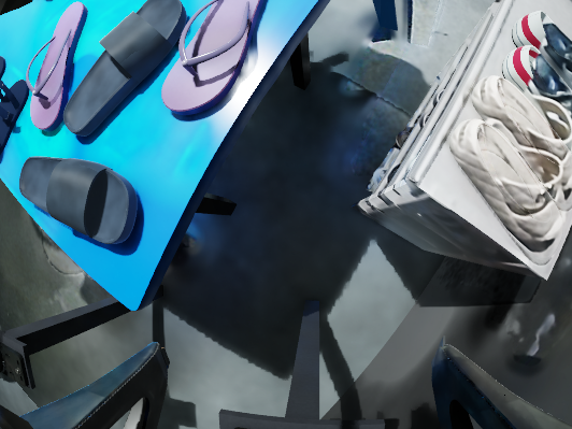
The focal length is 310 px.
Input: The point at <554, 66> and the dark gray slide sandal at <53, 181>: distance? Report lengths in cm. Leave out the unit.
Output: 79.6
Input: Estimate how far from the lens the dark gray slide sandal at <53, 181> is. Report lengths in cm. Leave out the unit.
Output: 34.4
Input: Please tell me the depth of the beige shoe at <503, 180> as seen from the camera. Report lengths in cm. Leave out the unit.
Output: 38.0
Input: Does the camera see the point at <560, 283> from a shorter distance than the purple flip flop at <232, 23>? Write 1 for yes and 0 for no.
Output: 0
Input: Tell me how far into the scene the point at <45, 71> sits, measured from the camera. Report lengths in cm. Leave out the unit.
Output: 40.4
Input: is the point at <69, 139> further away than 30 centimeters from cam
Write 1 for yes and 0 for no.
Output: 1
Input: How much farther into the scene does the point at <26, 362> lie than the point at <76, 182>? Report lengths in cm. Leave out the unit.
Output: 5.7
Input: What's the distance to the point at <554, 66> from the camera position? Report lengths in cm. Leave out the unit.
Output: 34.9
